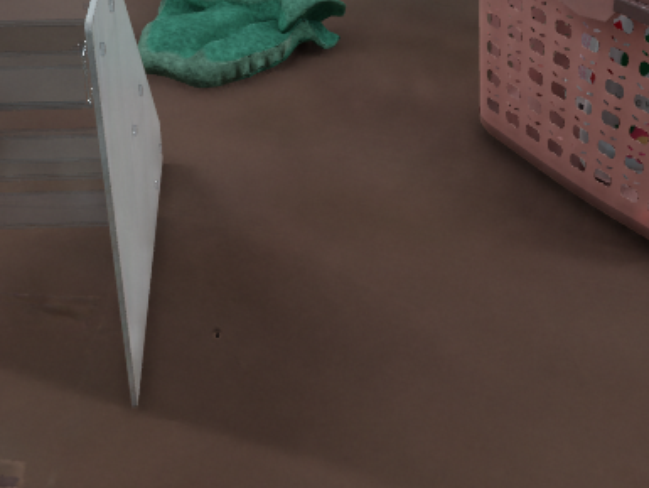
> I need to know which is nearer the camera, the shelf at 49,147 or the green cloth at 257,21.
the shelf
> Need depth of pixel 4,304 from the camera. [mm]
640 mm
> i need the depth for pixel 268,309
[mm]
640 mm
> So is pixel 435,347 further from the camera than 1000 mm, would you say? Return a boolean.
false
